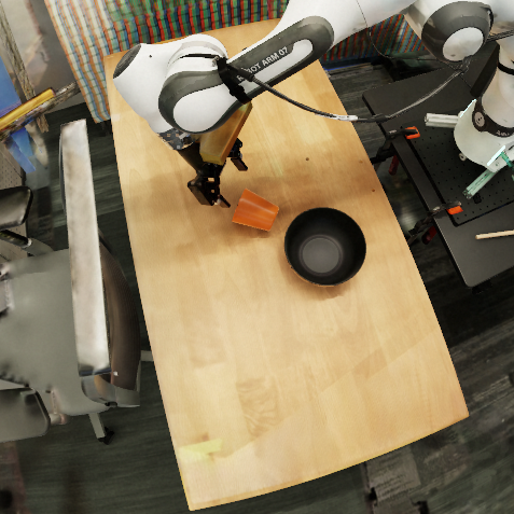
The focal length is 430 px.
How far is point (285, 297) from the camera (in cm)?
87.3
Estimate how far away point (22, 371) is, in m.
1.054
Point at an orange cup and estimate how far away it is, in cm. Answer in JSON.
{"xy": [255, 216], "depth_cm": 89.2}
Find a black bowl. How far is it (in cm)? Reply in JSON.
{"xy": [328, 233], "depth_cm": 92.1}
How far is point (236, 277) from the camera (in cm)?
89.7
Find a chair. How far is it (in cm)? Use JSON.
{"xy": [25, 353], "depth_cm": 107.6}
